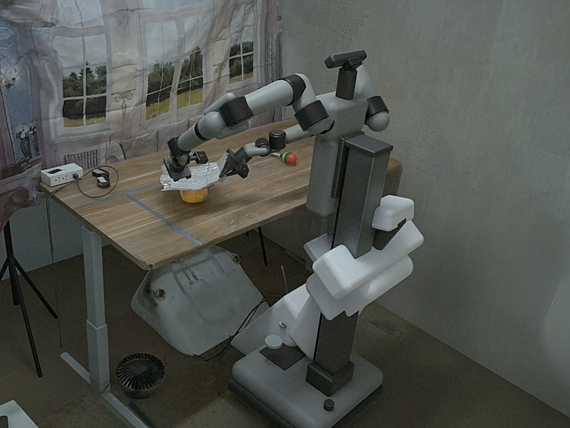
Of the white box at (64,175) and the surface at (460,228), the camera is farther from the surface at (460,228).
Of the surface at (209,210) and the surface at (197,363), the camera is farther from the surface at (197,363).
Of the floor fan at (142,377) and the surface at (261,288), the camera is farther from the surface at (261,288).
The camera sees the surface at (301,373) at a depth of 2.43 meters.
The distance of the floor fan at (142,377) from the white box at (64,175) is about 0.89 meters.
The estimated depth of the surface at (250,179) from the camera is 2.53 meters.
